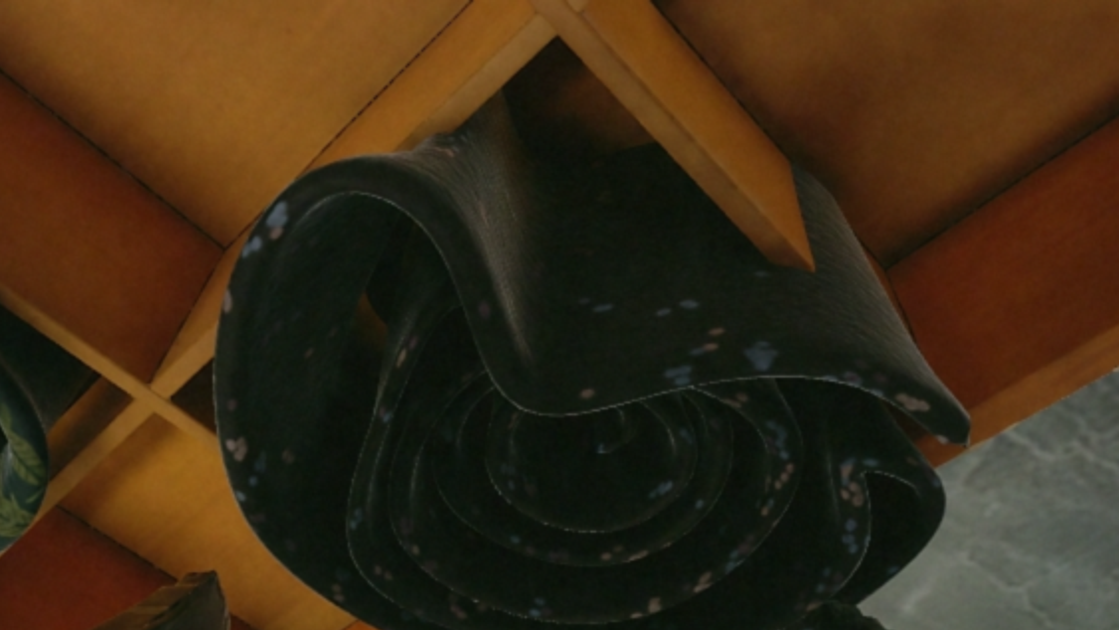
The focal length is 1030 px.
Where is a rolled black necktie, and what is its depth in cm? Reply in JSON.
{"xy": [664, 454], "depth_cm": 16.2}
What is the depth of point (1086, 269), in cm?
15.1
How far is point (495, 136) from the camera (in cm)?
15.0
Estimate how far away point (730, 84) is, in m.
0.168
